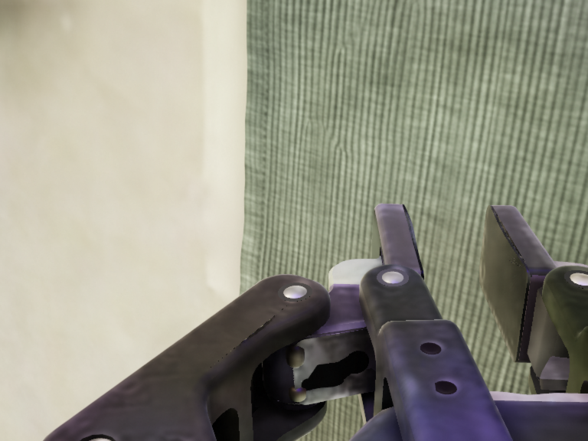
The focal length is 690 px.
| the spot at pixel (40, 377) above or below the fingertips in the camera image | Below |
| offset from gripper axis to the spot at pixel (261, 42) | Left by 5.4 cm, up by 3.0 cm |
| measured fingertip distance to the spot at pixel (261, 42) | 13.3 cm |
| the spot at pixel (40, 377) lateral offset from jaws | Left by 22.3 cm |
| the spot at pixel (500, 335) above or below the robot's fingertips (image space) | Below |
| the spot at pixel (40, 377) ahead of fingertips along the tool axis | 23.6 cm |
